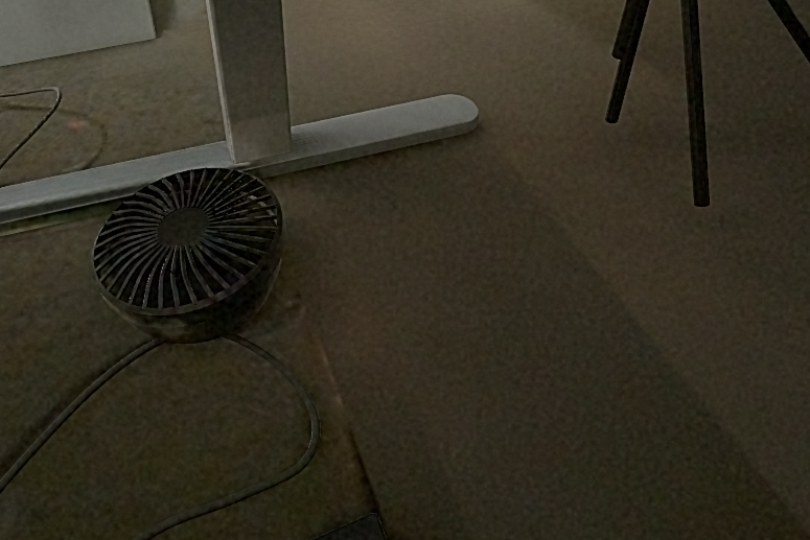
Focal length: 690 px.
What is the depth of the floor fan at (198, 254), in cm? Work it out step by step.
True span: about 19.6 cm
Opposite edges: (103, 298), (283, 215)
Apparent span = sqrt((283 - 103)^2 + (298 - 215)^2) = 198 px
Depth = focal length * true span / apparent span = 690 * 19.6 / 198 = 68.3 cm
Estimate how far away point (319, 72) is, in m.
1.106
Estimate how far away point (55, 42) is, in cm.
116.7
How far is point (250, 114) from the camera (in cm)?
84.0
